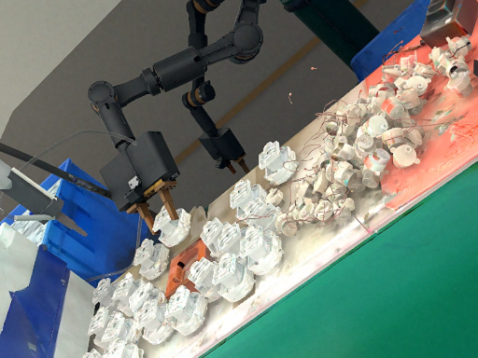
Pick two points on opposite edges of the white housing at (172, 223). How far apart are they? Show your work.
True span ≈ 7.2 cm
Endpoints: (160, 241), (183, 208)
Span in pixels = sqrt((183 - 160)^2 + (241 - 208)^2) = 40 px
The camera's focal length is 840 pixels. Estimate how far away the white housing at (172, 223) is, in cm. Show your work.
Distance from the camera = focal length * true span / span in pixels = 840 * 7.2 / 40 = 151.2 cm
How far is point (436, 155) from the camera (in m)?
1.185
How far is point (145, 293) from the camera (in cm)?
150.9
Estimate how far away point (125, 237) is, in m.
2.149
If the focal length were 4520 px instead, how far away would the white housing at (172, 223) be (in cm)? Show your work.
Distance from the camera = focal length * true span / span in pixels = 4520 * 7.2 / 40 = 813.6 cm
